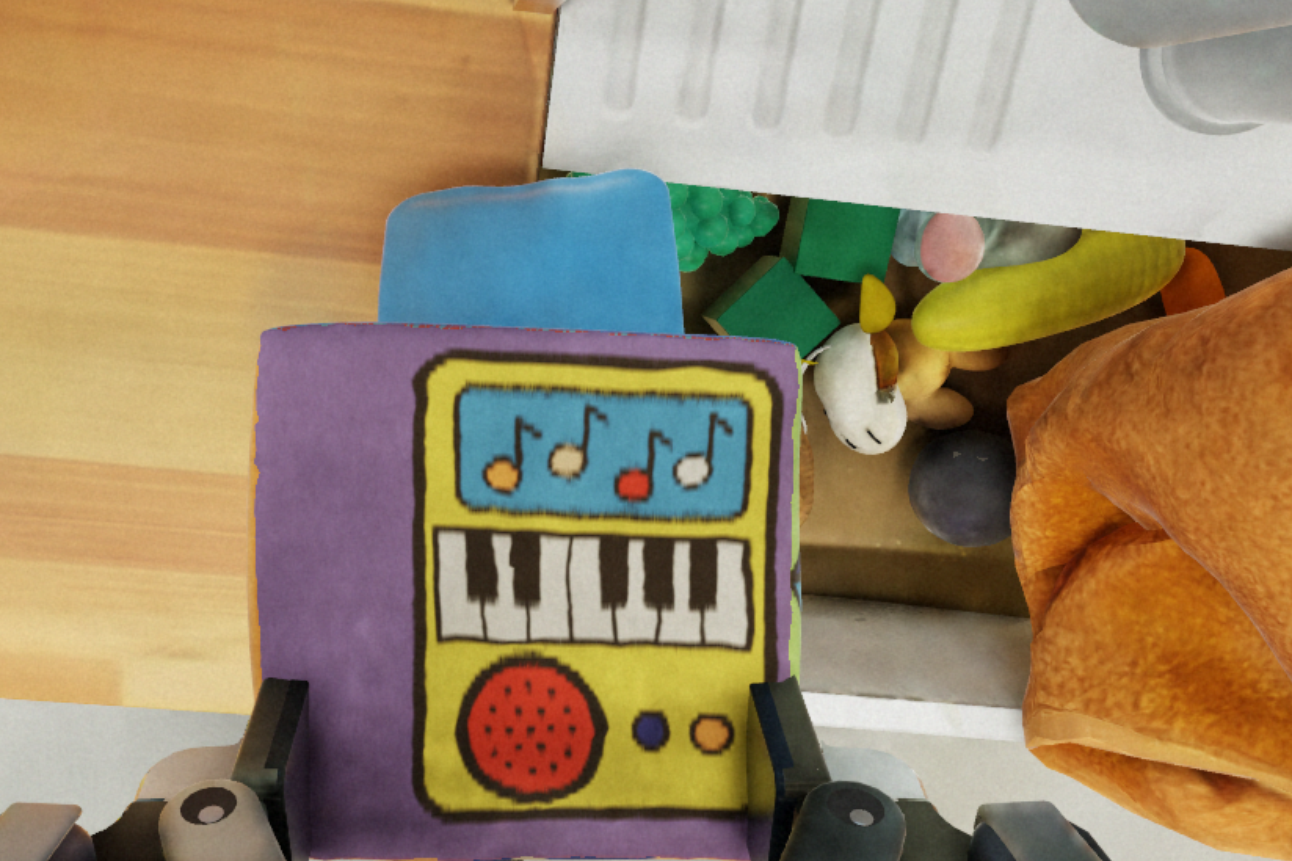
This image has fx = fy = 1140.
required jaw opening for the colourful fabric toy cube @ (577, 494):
3 inches
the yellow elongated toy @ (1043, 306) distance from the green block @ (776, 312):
3 inches
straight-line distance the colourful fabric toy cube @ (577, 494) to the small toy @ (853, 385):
9 inches
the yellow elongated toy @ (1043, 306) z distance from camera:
14 inches
